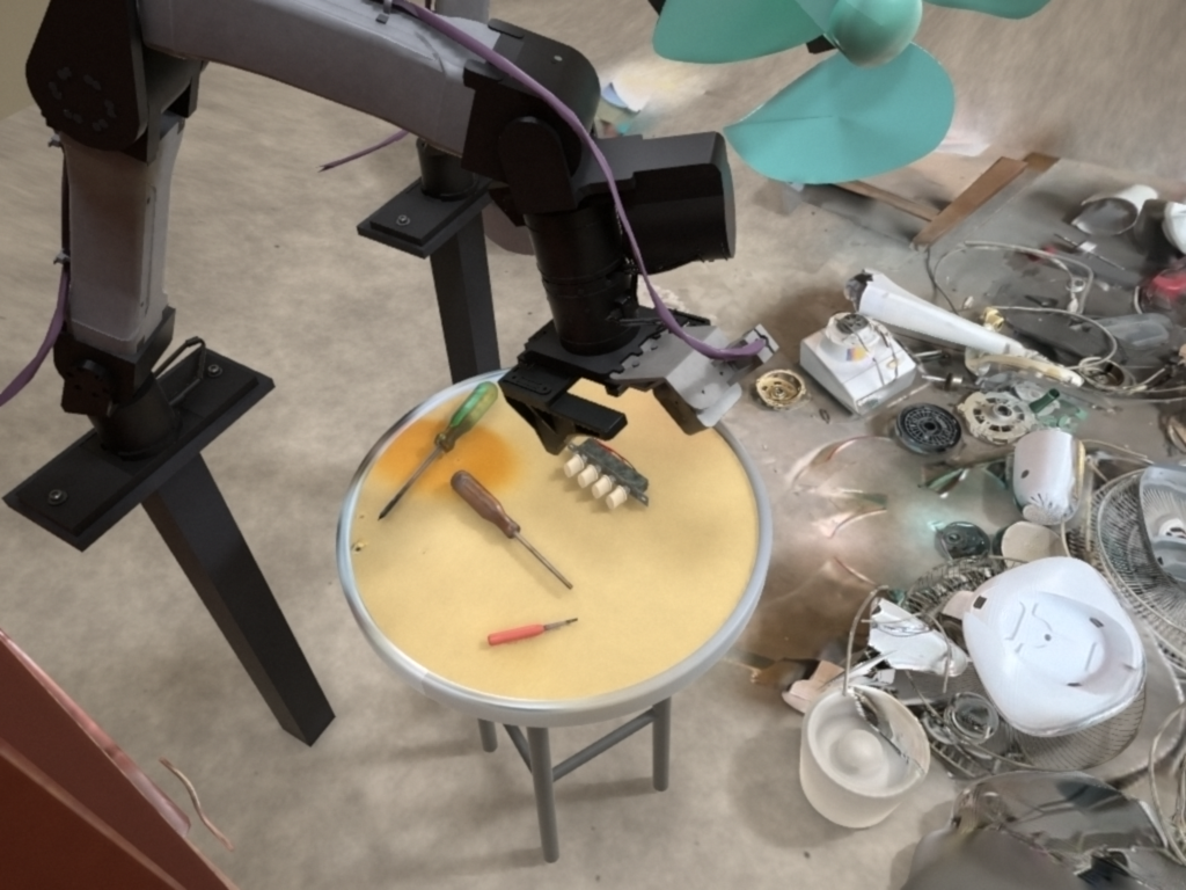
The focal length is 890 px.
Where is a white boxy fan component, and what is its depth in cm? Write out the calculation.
Pixel: (851, 371)
Edges: (827, 325), (887, 399)
Apparent span = sqrt((887 - 827)**2 + (399 - 325)**2) = 95 px
Actual span ~ 17.6 cm
Depth = focal length * actual span / apparent span = 890 * 17.6 / 95 = 164.9 cm
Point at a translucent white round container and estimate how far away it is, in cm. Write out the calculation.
Pixel: (875, 741)
Edges: (865, 686), (865, 827)
Apparent span = 827 - 686 = 141 px
Actual span ~ 17.3 cm
Depth = focal length * actual span / apparent span = 890 * 17.3 / 141 = 109.2 cm
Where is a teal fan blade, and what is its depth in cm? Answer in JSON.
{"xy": [894, 108], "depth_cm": 84.5}
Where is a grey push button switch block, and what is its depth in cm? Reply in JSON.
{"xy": [605, 465], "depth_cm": 80.8}
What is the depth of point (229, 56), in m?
0.482
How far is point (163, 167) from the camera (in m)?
0.575
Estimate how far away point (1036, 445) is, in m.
1.456
